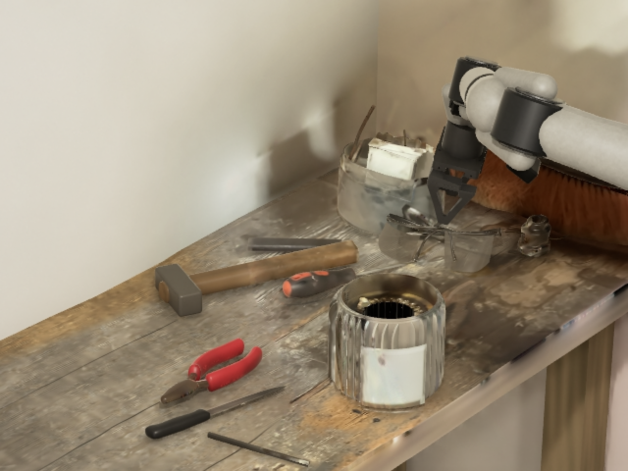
What depth would a depth sensor at the camera report for the small stepped cylinder at pixel (539, 240) (feet)? Digits only.
10.6
What depth would a depth sensor at the camera report for the ribbed metal cylinder at pixel (395, 343) (feet)? Digits only.
9.2
What depth would a depth sensor at the camera report for point (596, 356) (feet)? Digits only.
11.0
What depth would a depth sensor at the camera report for the hammer at pixel (173, 287) (feet)? Digits only.
10.1
